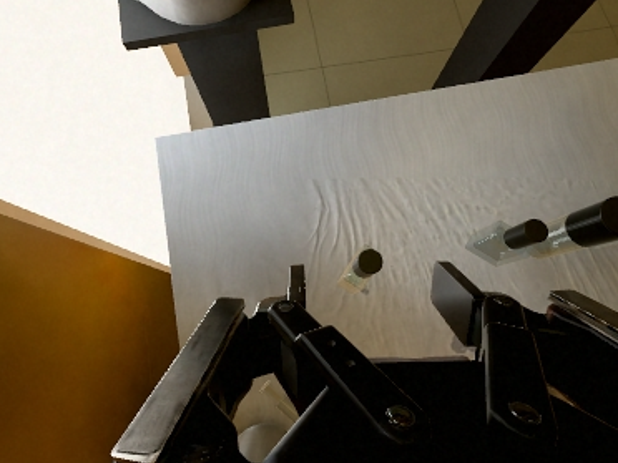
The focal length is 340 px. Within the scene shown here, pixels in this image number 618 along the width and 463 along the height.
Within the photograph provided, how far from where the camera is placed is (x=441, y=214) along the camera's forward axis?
352 millimetres

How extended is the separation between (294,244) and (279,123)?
135mm

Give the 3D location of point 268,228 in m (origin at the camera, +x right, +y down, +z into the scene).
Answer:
(-0.042, -0.003, 0.344)

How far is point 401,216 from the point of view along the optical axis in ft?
1.150

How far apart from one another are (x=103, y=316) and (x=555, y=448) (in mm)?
359

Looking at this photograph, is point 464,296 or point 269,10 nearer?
point 464,296

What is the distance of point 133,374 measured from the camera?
0.361m

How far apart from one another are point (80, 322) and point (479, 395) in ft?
1.039

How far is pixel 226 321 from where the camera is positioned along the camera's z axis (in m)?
0.103

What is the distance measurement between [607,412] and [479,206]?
28.1 cm

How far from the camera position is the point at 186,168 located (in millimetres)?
357

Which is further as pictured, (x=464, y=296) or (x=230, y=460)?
(x=464, y=296)

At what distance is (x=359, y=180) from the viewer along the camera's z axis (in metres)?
0.359

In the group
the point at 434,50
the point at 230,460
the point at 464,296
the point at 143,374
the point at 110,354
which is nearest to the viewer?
the point at 230,460

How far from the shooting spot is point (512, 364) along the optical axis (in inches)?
3.29

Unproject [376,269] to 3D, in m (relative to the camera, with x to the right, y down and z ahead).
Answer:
(0.050, 0.029, 0.257)

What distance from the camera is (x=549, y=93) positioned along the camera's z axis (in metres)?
0.391

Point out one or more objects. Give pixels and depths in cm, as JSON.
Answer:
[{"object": "square bottle", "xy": [492, 241], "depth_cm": 30.0}]
